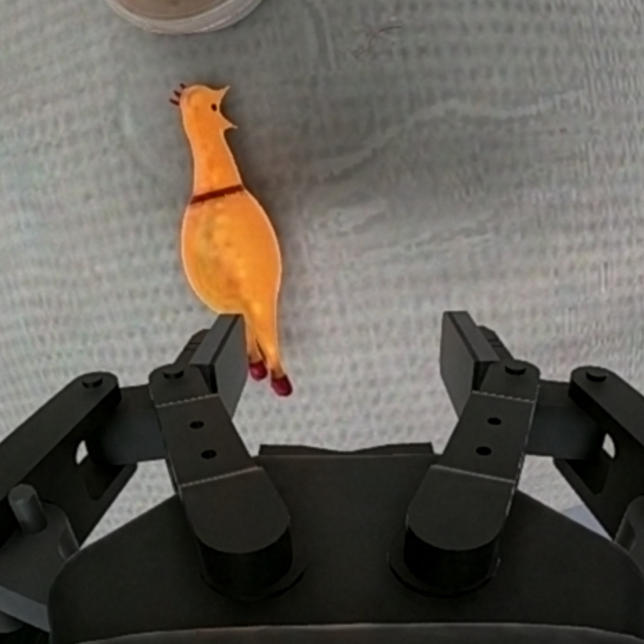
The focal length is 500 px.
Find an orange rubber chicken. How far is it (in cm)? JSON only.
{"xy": [225, 236], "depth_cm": 20.7}
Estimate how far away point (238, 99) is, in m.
0.230
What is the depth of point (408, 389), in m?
0.274
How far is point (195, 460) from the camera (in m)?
0.070
